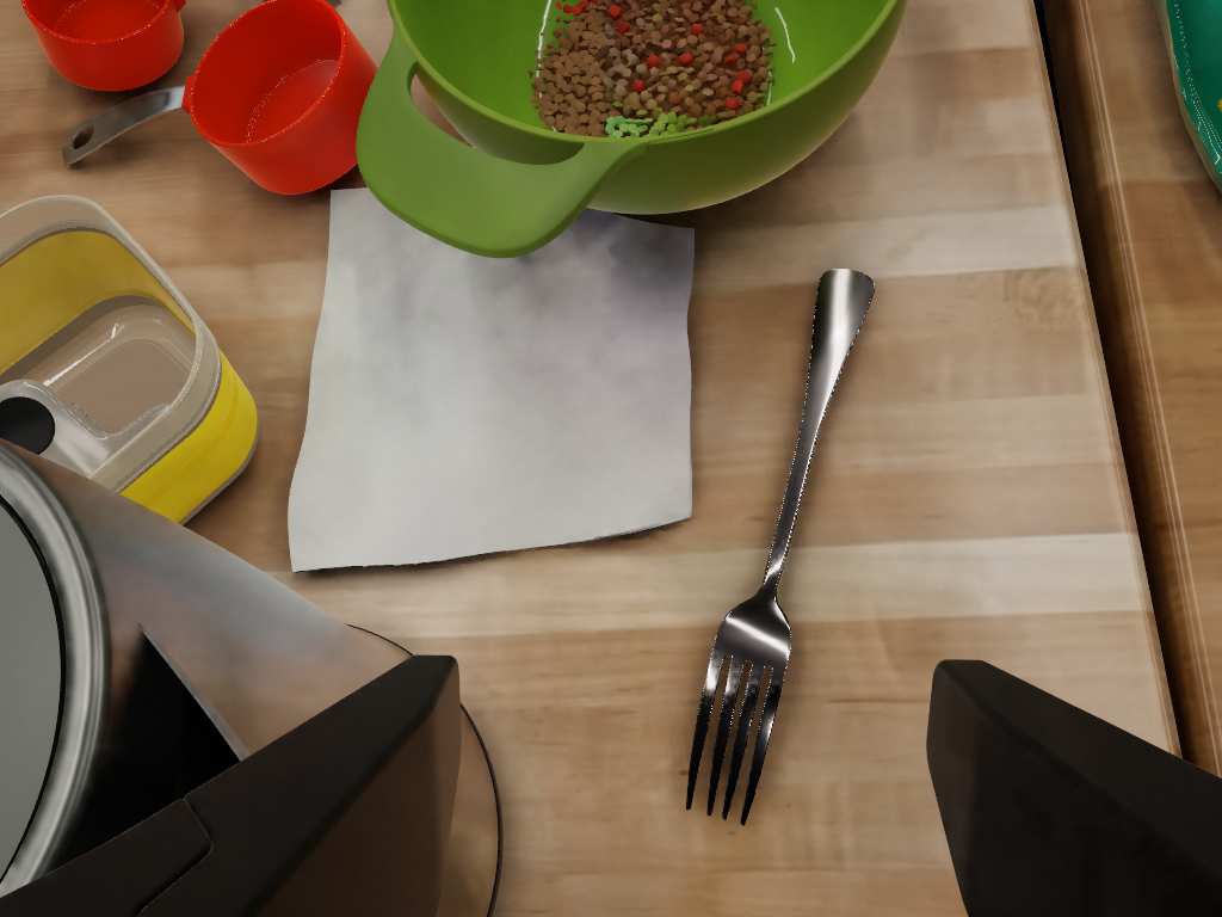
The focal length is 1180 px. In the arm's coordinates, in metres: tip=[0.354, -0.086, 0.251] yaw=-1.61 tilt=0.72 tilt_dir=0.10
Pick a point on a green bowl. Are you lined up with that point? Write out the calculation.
Green bowl: at (827, 73)
Spot straight below the gripper: (748, 885)
Error right in the picture ≈ 0.036 m
Error up in the picture ≈ 0.237 m
Picture right, in the arm's axes = (cos(yaw), sin(yaw)) = (cos(-1.61), sin(-1.61)) = (-0.039, -0.999)
Picture up, in the arm's axes = (-sin(yaw), cos(yaw)) = (0.999, -0.039)
Move = error right × picture right + error up × picture up = 0.036 × (-0.039, -0.999) + 0.237 × (0.999, -0.039) = (0.235, -0.045) m
Goal = tip + move = (0.354, -0.086) + (0.235, -0.045) = (0.589, -0.131) m
Length of the move = √(0.235² + (-0.045)²) = 0.239 m
Lined up (within 0.02 m)? 0.239 ≥ 0.02, so no
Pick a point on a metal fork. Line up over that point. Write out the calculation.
Metal fork: at (772, 641)
Spot straight below the gripper: (748, 885)
Error right in the picture ≈ 0.010 m
Error up in the picture ≈ 0.072 m
Picture right, in the arm's axes = (cos(yaw), sin(yaw)) = (cos(-1.61), sin(-1.61)) = (-0.039, -0.999)
Picture up, in the arm's axes = (-sin(yaw), cos(yaw)) = (0.999, -0.039)
Move = error right × picture right + error up × picture up = 0.010 × (-0.039, -0.999) + 0.072 × (0.999, -0.039) = (0.072, -0.013) m
Goal = tip + move = (0.354, -0.086) + (0.072, -0.013) = (0.426, -0.099) m
Length of the move = √(0.072² + (-0.013)²) = 0.073 m
Lined up before the move (within 0.02 m)? 0.073 ≥ 0.02, so no
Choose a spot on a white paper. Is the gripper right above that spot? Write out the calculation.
White paper: at (512, 413)
Spot straight below the gripper: (748, 885)
Error right in the picture ≈ -0.081 m
Error up in the picture ≈ 0.165 m
Picture right, in the arm's axes = (cos(yaw), sin(yaw)) = (cos(-1.61), sin(-1.61)) = (-0.039, -0.999)
Picture up, in the arm's axes = (-sin(yaw), cos(yaw)) = (0.999, -0.039)
Move = error right × picture right + error up × picture up = -0.081 × (-0.039, -0.999) + 0.165 × (0.999, -0.039) = (0.168, 0.074) m
Goal = tip + move = (0.354, -0.086) + (0.168, 0.074) = (0.522, -0.012) m
Length of the move = √(0.168² + 0.074²) = 0.184 m
Lined up (within 0.02 m)? 0.184 ≥ 0.02, so no
